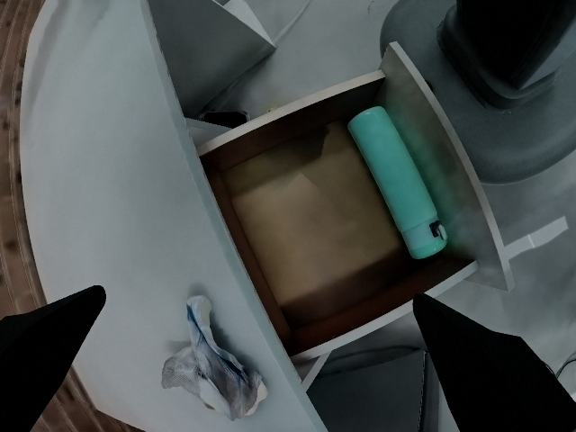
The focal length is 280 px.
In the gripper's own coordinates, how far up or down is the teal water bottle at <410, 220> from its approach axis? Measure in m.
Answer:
down 0.066
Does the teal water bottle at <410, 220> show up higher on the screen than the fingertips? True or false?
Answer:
true
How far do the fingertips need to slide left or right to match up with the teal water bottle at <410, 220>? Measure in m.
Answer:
right 0.182
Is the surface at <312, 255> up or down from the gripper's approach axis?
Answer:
down
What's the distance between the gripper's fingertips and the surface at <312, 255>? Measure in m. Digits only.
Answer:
0.337
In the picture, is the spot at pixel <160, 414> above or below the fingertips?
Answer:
below
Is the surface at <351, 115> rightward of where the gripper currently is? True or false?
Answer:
true
